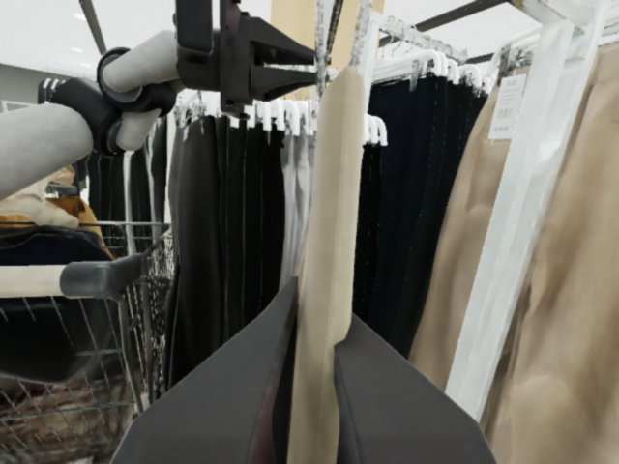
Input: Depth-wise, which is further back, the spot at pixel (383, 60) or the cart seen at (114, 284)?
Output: The spot at pixel (383, 60)
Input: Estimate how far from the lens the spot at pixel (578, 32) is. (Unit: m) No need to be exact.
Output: ~0.34 meters
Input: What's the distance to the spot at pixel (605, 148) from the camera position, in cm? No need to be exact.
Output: ~35 centimeters
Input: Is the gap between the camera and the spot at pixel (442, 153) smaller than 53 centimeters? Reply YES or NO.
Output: NO
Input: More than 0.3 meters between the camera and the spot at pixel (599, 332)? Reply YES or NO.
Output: YES
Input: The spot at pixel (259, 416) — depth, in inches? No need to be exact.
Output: ~2 inches
